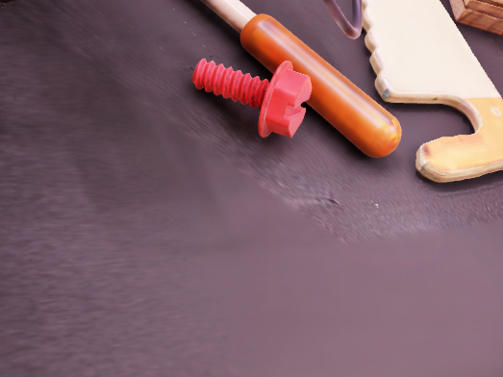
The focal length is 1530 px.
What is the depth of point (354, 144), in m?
0.680
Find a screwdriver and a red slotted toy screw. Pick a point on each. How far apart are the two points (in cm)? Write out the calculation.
Screwdriver: pixel (368, 119), depth ≈ 67.1 cm
Red slotted toy screw: pixel (272, 104), depth ≈ 64.2 cm
Difference in the image plane ≈ 4.1 cm
Depth difference = 67.1 - 64.2 = 2.9 cm
Straight-line distance = √(difference in the image plane² + depth difference²) = √(4.1² + 2.9²) = 5.0 cm
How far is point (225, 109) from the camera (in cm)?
66.2
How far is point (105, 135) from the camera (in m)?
0.614
